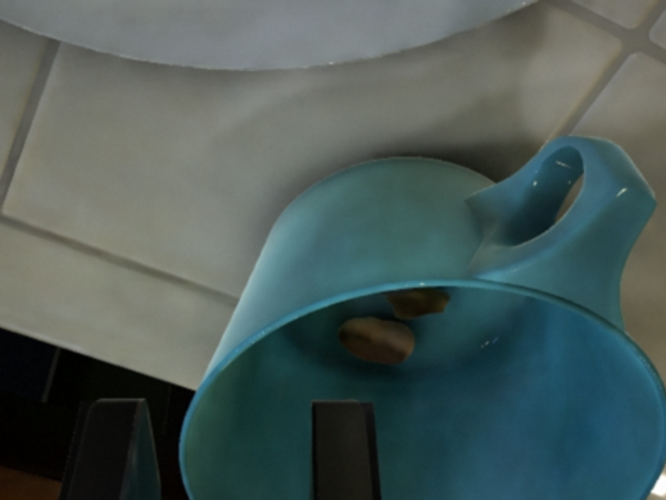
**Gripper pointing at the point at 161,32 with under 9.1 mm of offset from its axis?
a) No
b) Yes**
a)

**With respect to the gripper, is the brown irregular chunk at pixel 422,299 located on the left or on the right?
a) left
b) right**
b)

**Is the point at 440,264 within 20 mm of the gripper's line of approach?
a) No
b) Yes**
a)

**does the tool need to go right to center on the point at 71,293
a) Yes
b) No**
b)

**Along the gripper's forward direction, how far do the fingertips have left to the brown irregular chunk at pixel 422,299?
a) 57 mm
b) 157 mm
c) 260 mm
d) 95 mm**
d)

